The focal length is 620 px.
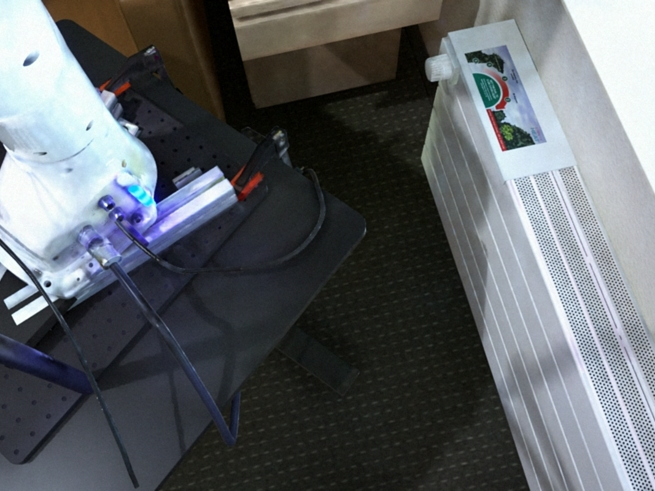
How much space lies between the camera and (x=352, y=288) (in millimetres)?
1566

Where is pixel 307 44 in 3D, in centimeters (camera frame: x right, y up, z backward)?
(-3.7, 38.2, -118.3)

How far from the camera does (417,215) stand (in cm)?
163.3

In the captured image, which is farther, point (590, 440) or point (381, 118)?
point (381, 118)

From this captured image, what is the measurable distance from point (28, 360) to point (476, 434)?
1089 mm

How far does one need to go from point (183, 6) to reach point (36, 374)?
2.503 feet

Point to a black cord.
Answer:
(189, 270)

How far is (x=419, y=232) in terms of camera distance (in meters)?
1.61

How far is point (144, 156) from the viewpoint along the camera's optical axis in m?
0.77

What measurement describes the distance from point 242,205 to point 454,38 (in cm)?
52.6

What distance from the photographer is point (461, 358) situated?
1491mm

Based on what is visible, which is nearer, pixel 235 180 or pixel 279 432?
pixel 235 180

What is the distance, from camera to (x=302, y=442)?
4.705 feet

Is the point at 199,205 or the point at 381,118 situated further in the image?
the point at 381,118

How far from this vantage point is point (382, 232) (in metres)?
1.62

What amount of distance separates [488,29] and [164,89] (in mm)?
573

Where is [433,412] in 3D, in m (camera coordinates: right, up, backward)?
(0.246, -0.386, -1.448)

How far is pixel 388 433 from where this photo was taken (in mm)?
1434
